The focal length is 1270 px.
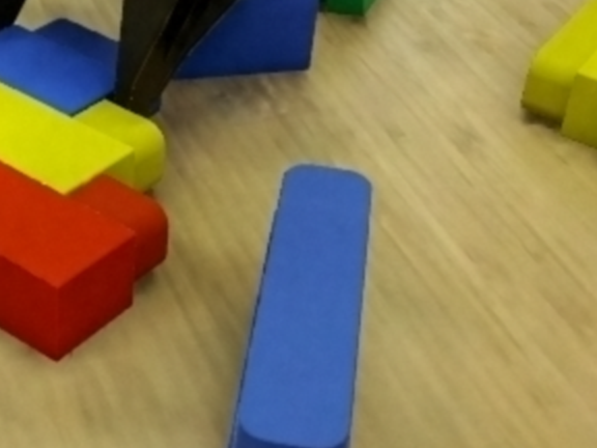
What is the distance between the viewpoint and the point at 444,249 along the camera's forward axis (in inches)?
18.72

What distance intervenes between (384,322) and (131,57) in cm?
13.3

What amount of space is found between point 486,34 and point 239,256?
0.22 metres

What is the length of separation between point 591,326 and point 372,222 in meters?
0.09

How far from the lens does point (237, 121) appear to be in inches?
20.93

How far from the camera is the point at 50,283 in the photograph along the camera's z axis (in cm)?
38.5

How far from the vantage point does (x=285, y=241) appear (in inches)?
14.58

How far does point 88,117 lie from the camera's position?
46.5cm

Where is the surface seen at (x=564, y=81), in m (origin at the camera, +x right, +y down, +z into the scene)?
(0.111, -0.059, 0.540)

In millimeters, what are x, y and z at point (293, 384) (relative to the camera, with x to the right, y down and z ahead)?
(-1, 41, 322)

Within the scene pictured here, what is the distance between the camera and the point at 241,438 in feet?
1.02

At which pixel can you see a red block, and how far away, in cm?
(52, 278), 38.6 cm

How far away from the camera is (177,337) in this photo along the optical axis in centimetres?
41.9

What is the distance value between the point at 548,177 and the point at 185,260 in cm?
16.2

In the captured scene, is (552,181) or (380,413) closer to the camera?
(380,413)

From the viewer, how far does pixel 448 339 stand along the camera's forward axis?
435 millimetres
